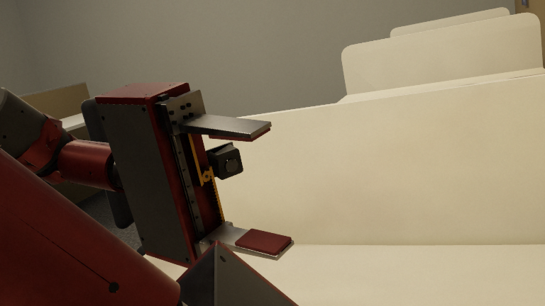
Distance (pixel (173, 169), pixel (153, 158)) (m) ... 0.019
pixel (9, 110) / pixel (106, 122) distance (m) ... 0.122
depth reading for pixel (11, 191) (m) ... 0.152
pixel (153, 158) range from camera (m) ... 0.385
pixel (173, 169) depth (m) ... 0.382
camera depth of pixel (55, 266) (m) ... 0.151
direct distance pixel (59, 277)–pixel (11, 191) (m) ... 0.032
